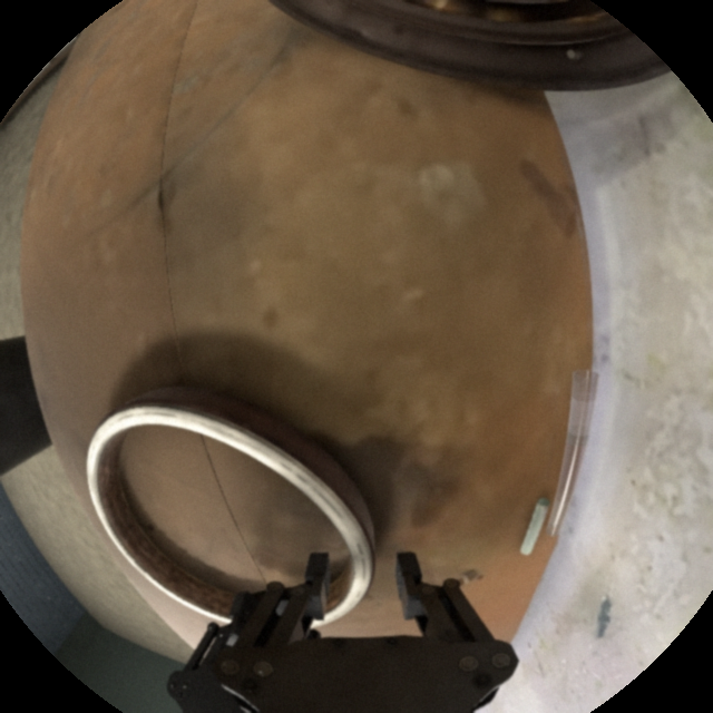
For this image, determine the depth of the large round ring at x=348, y=501. Measure in millimeters. Answer: I'd estimate 102 millimetres.
need distance the clear plastic tube at x=582, y=432 to the large round ring at x=348, y=501
Measure in millimeters. Answer: Estimated: 112 millimetres.
From where this photo was taken, how far away is the point at x=348, y=499? Measure in millimeters. Answer: I'd say 104 millimetres.
